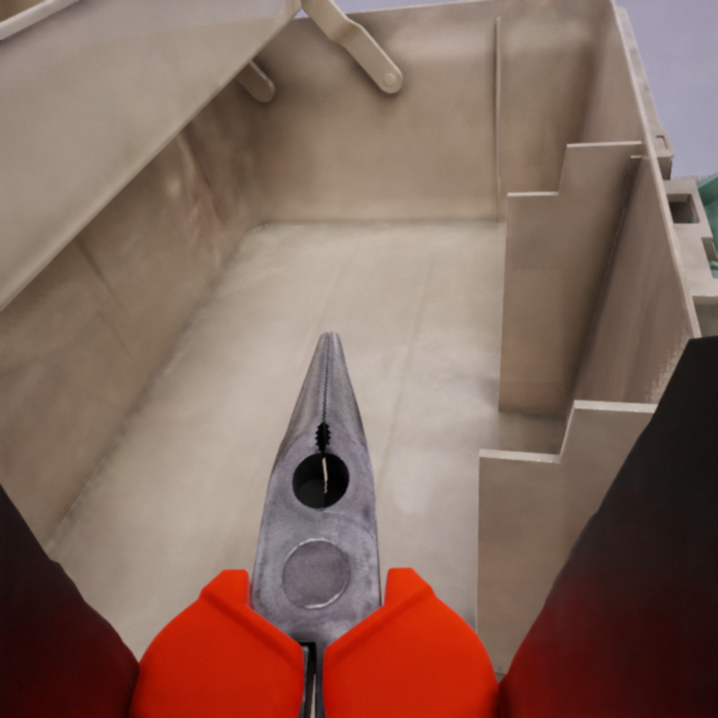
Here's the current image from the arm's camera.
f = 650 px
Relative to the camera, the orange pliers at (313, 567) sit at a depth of 90 millimeters.
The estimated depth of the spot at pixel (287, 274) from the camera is 354 millimeters.
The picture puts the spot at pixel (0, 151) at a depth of 135 millimeters.
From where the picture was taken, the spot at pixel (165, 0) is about 191 millimeters away.
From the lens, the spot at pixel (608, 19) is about 274 millimeters away.
